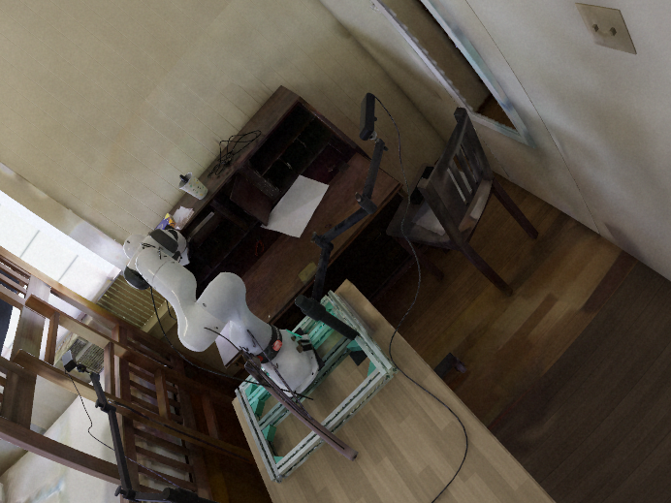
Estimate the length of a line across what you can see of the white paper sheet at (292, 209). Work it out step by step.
Physical size ≈ 27.0 cm
Edges: (280, 232), (310, 179)
Size in pixels = sqrt((310 - 280)^2 + (232 - 179)^2) = 61 px
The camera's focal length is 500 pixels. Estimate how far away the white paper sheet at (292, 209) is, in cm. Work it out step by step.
Depth = focal length * physical size / size in pixels = 500 * 27.0 / 61 = 221.3 cm
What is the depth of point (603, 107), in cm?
104.1
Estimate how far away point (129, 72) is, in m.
2.157
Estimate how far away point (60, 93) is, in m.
2.102
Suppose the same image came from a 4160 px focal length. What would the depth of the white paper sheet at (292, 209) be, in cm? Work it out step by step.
Depth = focal length * physical size / size in pixels = 4160 * 27.0 / 61 = 1841.3 cm
